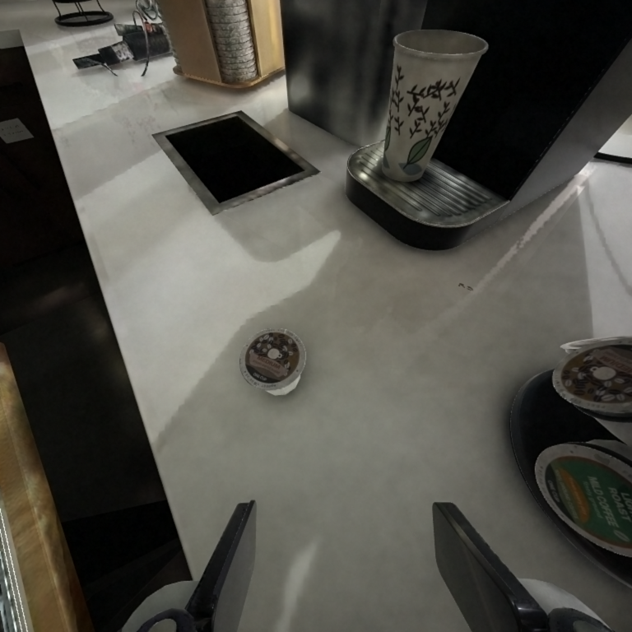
When you look at this photo, can you tell me which of the two, the wire mug tree near column 58, row 22 or the white coffee pod near column 269, row 352, is positioned farther away from the camera that took it? the wire mug tree
Which has the larger depth value, the spot at pixel column 91, row 533 or the white patterned paper cup near column 430, row 54? the spot at pixel column 91, row 533
The black gadget near column 155, row 34 farther than the spot at pixel column 401, row 205 by, in mm? 390 mm
How far from the camera would you say the spot at pixel column 262, row 174 is, in mm? 727 mm
What's the depth of the spot at pixel column 566, row 440 in this frame, in mm? 180 mm
Along the viewing direction, how far away is the spot at pixel column 91, row 267, in mm? 1453 mm
farther from camera: the spot at pixel column 419, row 35 or the spot at pixel column 167, row 535? the spot at pixel column 167, row 535
